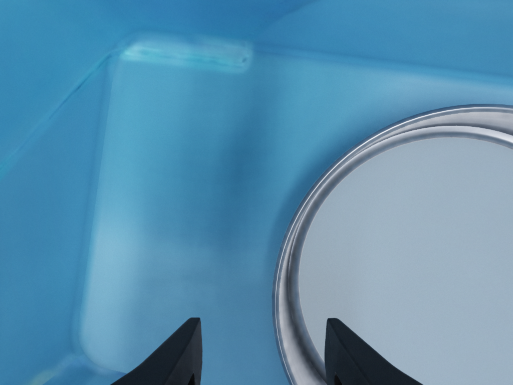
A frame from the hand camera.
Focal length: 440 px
Q: from the fingertips, is the spot at pixel column 89, row 29 under 6 cm away
Answer yes or no.
A: No
Q: from the fingertips, is the spot at pixel column 8, row 145 under 5.9 cm away
Answer yes or no.
A: No
Q: from the fingertips, is the spot at pixel column 1, row 115 under 9 cm away
Answer yes or no.
A: No
